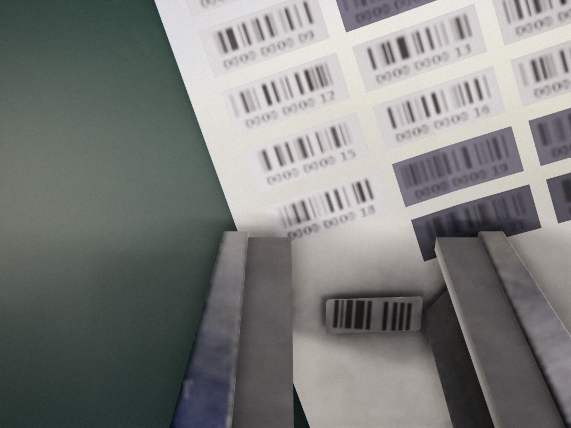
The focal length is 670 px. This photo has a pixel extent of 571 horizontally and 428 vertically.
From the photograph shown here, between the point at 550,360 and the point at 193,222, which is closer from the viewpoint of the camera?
the point at 550,360

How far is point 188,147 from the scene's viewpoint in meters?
0.126

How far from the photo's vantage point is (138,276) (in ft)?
0.430

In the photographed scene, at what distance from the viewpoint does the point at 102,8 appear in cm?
12.2

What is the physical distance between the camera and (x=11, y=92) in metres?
0.125

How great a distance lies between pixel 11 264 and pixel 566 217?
10.5 centimetres

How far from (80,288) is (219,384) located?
56 mm

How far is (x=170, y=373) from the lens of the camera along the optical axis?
0.441 ft

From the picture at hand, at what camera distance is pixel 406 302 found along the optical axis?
4.95 inches

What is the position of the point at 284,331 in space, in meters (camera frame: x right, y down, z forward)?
(0.000, 0.017, 0.096)

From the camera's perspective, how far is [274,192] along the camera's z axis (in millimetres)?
126

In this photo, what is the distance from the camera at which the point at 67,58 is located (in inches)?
4.88

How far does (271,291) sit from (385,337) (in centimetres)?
3.6

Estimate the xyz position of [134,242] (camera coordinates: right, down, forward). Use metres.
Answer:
(-0.029, 0.005, 0.130)

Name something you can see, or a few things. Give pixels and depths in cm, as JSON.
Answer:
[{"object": "small barcode label sticker", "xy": [392, 314], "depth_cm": 12.6}]

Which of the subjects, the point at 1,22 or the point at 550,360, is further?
the point at 1,22

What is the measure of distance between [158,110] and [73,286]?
0.126ft
